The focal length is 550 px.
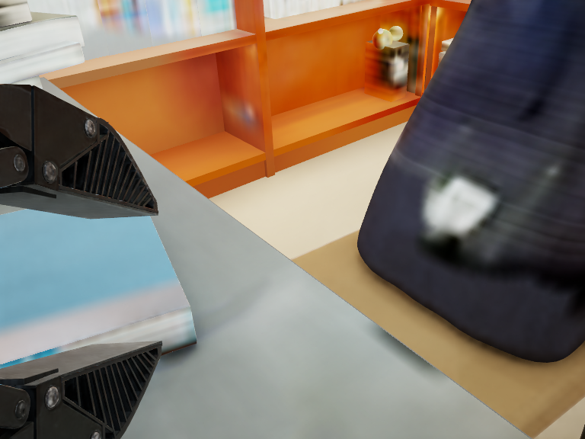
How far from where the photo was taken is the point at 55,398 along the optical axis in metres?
0.127

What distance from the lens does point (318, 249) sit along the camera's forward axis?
2.724 ft

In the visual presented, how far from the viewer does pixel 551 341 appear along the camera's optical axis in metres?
0.599

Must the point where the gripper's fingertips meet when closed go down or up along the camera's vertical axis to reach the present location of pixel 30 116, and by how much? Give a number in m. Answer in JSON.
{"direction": "up", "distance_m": 0.051}

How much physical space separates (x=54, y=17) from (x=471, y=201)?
490mm

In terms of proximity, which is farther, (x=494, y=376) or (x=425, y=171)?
(x=425, y=171)

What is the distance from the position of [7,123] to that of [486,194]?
0.600m

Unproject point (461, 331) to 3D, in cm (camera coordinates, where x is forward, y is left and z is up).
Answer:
(66.6, -20.6, -13.6)

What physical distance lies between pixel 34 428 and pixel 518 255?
0.575m

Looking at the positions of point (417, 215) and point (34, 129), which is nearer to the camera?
point (34, 129)

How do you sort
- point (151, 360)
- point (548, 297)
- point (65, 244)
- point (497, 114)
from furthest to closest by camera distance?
point (497, 114) → point (548, 297) → point (65, 244) → point (151, 360)

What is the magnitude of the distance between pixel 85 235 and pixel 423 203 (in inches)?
18.44

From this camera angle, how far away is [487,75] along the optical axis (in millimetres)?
706

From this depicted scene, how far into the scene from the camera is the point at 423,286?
0.683 meters

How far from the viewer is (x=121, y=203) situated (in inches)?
6.57

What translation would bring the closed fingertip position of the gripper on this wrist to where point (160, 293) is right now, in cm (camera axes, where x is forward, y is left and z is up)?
(8.6, 1.0, -1.1)

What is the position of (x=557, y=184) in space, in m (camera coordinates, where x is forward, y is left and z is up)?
(0.600, -0.291, 0.039)

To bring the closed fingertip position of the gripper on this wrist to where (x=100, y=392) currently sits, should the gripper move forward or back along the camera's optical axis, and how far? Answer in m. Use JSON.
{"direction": "back", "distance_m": 0.047}

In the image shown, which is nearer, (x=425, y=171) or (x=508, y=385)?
(x=508, y=385)

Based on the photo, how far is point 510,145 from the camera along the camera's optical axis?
64.8cm

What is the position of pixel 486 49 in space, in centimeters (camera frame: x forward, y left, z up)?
(72.1, -25.6, 22.4)

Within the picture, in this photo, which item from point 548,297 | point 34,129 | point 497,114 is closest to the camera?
point 34,129

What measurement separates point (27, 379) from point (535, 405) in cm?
57.3

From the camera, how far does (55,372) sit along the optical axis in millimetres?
134

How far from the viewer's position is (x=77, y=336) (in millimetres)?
257

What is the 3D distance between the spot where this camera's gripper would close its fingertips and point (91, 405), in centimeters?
5.7

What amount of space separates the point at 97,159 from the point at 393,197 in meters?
0.609
